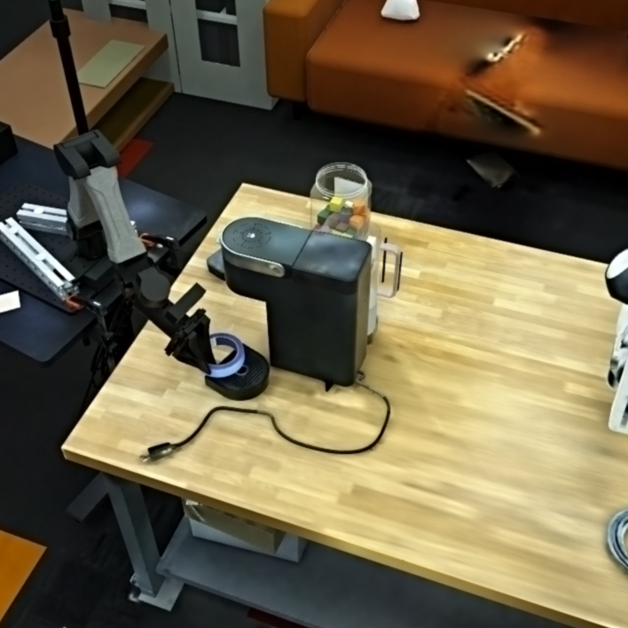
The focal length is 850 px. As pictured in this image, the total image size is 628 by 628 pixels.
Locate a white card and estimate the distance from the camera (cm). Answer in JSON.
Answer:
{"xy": [10, 304], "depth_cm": 194.4}

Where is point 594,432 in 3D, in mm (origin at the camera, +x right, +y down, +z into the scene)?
(559, 236, 1706)

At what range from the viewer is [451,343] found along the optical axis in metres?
1.87

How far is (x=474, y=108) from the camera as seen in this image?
3.24 metres

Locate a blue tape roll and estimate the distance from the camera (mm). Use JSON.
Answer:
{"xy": [220, 369], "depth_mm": 1726}

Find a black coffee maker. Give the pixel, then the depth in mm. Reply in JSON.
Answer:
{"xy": [327, 347], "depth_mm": 1717}

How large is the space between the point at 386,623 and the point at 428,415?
63.6cm

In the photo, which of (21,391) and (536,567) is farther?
(21,391)

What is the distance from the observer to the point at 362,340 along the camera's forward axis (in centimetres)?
176.1

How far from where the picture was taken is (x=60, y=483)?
98.06 inches

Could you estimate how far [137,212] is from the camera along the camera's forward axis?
218.1 cm

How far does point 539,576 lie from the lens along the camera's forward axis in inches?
58.79

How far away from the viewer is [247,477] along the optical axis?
163.7 centimetres

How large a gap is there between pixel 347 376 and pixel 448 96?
181.6 cm

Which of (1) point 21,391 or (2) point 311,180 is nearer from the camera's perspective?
(1) point 21,391

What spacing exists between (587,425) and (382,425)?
1.347 feet

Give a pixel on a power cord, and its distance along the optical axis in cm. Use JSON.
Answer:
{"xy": [165, 448], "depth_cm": 166.2}

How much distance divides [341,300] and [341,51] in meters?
2.01

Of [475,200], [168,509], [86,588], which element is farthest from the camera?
[475,200]

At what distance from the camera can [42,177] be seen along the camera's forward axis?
228.5 centimetres

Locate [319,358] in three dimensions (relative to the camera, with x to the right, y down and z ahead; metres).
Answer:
(0.012, 0.092, 1.751)
